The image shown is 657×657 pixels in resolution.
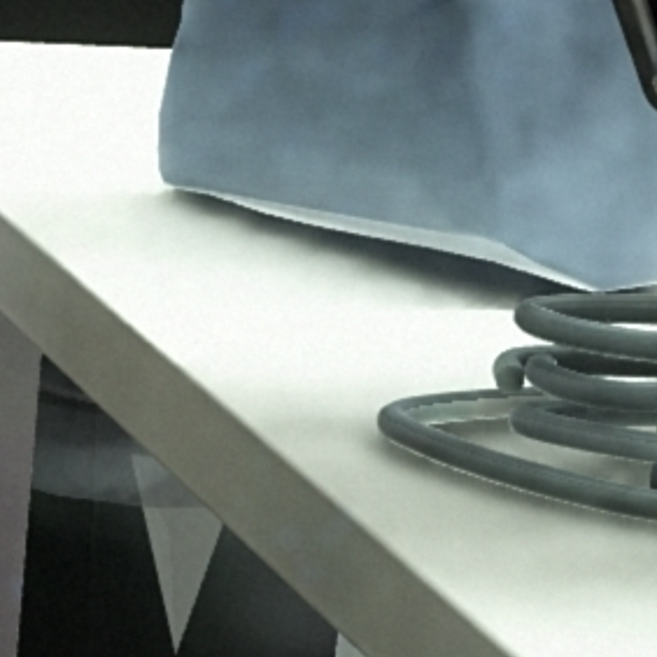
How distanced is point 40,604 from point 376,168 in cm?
102.2

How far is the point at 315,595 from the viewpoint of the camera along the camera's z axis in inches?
40.17

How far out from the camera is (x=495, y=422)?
109.3cm

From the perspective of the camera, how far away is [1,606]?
1551 millimetres

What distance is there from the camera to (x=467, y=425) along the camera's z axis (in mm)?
1088

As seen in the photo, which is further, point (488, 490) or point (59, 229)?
point (59, 229)

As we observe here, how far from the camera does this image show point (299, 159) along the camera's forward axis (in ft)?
4.181

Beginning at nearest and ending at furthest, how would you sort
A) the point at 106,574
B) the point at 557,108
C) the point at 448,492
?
the point at 448,492 → the point at 557,108 → the point at 106,574

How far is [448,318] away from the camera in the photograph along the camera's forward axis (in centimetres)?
120.1

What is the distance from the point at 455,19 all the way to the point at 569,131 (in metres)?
0.040

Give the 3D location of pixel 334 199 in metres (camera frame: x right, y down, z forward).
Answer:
(0.001, -0.033, 1.266)

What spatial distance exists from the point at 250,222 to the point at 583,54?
0.122 m

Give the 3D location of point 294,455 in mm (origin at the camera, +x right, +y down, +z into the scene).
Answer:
(-7, 27, 1044)

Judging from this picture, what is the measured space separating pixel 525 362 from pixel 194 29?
0.914 feet

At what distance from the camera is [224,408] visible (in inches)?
42.76

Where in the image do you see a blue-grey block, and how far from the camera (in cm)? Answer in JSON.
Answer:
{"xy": [290, 45], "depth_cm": 127.4}

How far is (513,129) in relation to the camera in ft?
3.981
